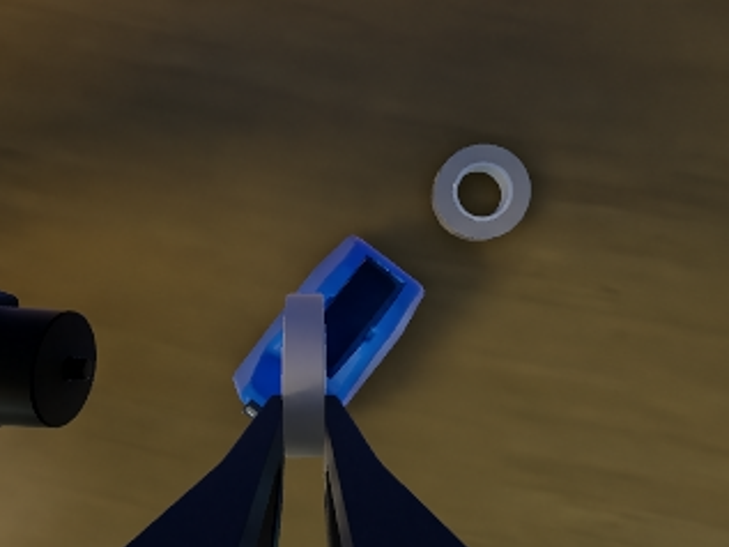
Query: How far into the scene is the spot at <5, 318>, counting from the camera, in centimeters?
Result: Looks like 7.8 centimetres.
Query: Calculate the distance from the spot at <270, 368> to the black spindle at pixel <19, 343>. Measure in centimeters.
Result: Just about 13.4 centimetres.
Query: camera to the spot at <293, 401> distance pls
Measure in centimeters.
Result: Maybe 9.8 centimetres.
Query: how far away is the white tape roll at pixel <297, 368> from the camera in this shot
Measure in centimeters.
Result: I'd estimate 9.9 centimetres.
Query: From where the camera sits, does the black spindle at pixel <19, 343> lie nearer than the spot at <270, 368>?
Result: Yep
Query: Give me the range from the camera to the spot at <31, 352>. Measure in centimeters.
Result: 7.4 centimetres from the camera.
